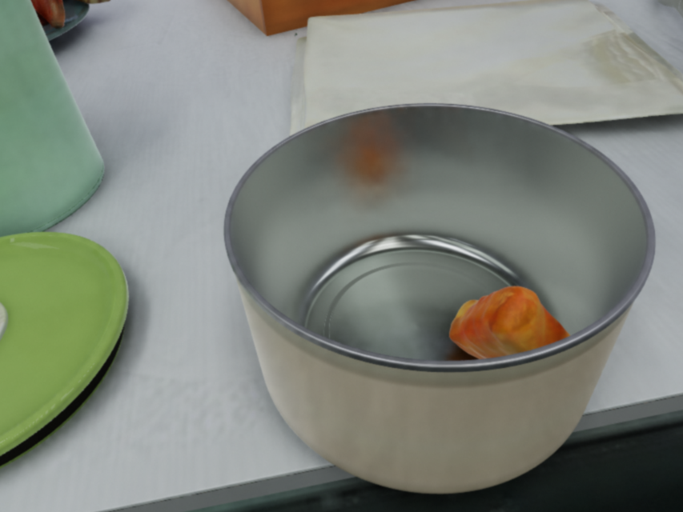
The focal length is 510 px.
camera to the metal bowl at pixel (435, 206) distance pls
The camera sees the metal bowl at pixel (435, 206) at a depth of 21.0 cm.
Distance of the surface at (148, 428) from the lens?
The surface at (148, 428) appears at a camera distance of 17.3 cm.
Compare the depth of the surface at (439, 261) and the surface at (645, 451); which is closer to the camera?
When the surface at (439, 261) and the surface at (645, 451) are compared by distance to the camera, the closer is the surface at (645, 451).
From the camera's viewpoint, is the surface at (440, 444) closer in than the surface at (312, 61)?
yes
the depth at the surface at (592, 197)?
The z-distance from the camera to the surface at (592, 197) is 16.1 cm.
